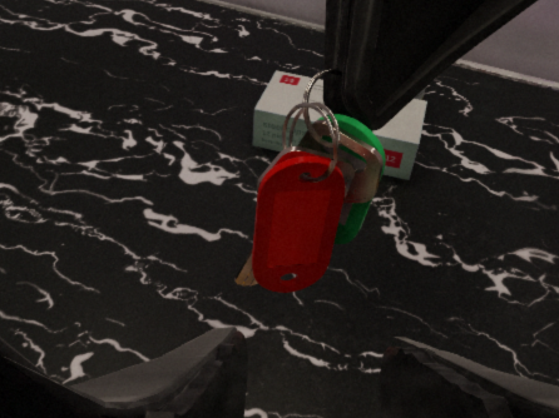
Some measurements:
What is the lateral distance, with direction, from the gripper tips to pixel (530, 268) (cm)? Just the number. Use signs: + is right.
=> +14.5
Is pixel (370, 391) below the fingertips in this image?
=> yes
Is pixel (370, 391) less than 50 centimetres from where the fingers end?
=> yes
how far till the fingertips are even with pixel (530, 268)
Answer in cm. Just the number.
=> 19.8
